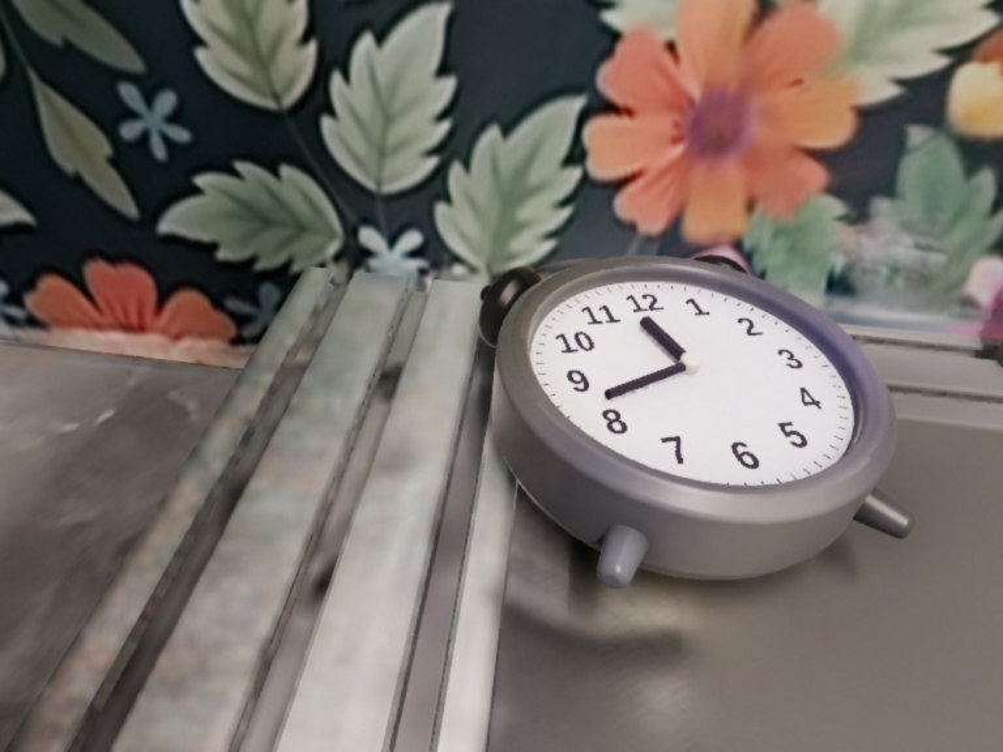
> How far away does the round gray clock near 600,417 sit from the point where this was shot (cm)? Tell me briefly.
The distance from the camera to the round gray clock near 600,417 is 16.4cm.
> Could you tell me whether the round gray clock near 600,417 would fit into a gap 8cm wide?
No.
